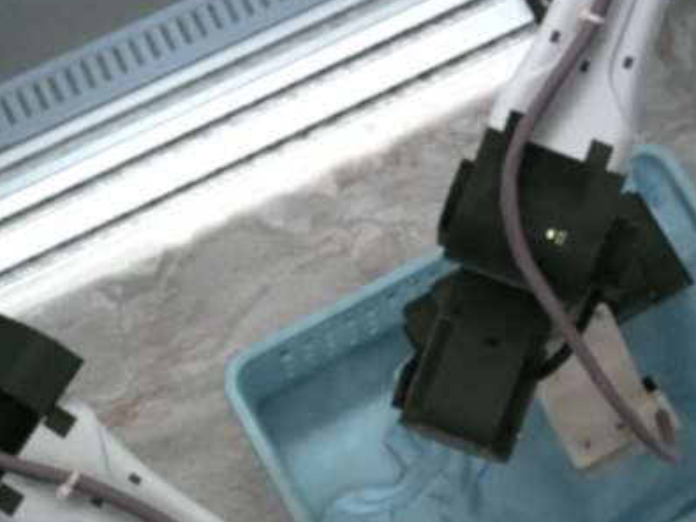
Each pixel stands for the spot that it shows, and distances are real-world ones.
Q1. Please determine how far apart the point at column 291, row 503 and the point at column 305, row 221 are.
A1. 21 cm.

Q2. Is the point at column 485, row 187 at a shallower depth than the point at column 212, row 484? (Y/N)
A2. Y.

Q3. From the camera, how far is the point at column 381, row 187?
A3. 129 cm.

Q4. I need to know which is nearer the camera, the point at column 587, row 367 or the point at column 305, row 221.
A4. The point at column 587, row 367.

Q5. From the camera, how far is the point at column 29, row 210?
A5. 130 cm.

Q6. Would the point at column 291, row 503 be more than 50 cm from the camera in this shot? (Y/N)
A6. Y.

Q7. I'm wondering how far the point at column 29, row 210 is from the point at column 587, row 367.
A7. 50 cm.

